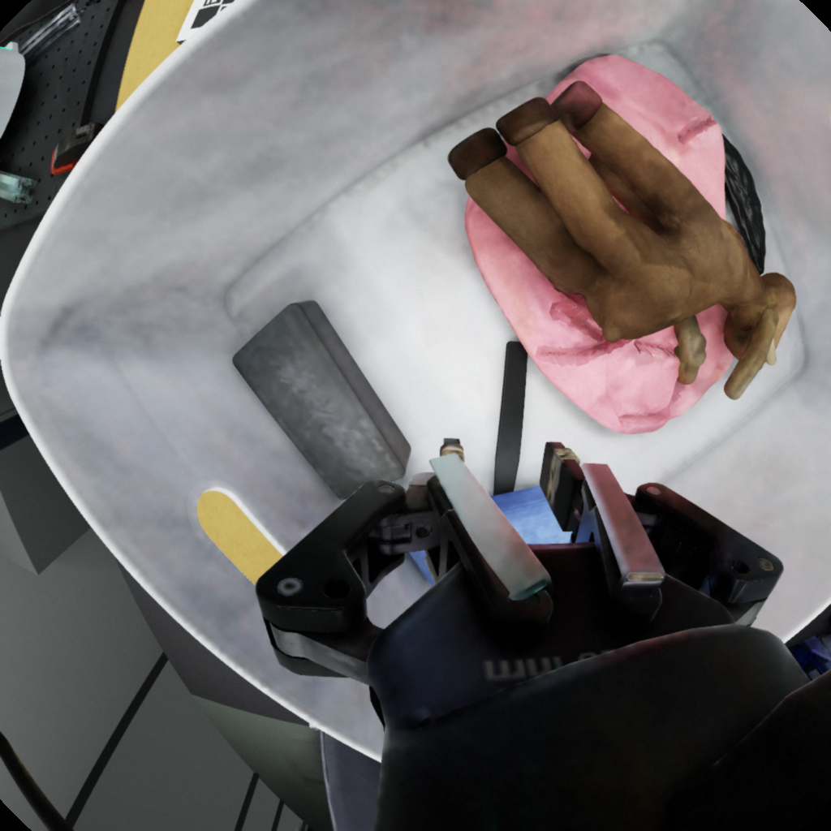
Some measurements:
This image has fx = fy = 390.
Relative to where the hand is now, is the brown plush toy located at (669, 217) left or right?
right
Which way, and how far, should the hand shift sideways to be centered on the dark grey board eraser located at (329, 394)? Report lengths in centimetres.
left: 8.5
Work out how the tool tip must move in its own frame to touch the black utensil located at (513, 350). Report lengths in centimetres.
right: 1.5; up: 3.8; forward: 6.6
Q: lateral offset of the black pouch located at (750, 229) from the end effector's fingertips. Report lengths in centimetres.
right: 18.0
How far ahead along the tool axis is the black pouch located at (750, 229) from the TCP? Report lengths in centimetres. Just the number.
5.4
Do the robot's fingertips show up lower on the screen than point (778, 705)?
nope
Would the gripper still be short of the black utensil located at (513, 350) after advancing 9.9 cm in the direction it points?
nope
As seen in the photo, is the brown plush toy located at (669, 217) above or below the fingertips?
above
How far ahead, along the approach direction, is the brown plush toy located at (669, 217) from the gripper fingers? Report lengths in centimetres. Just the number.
1.3
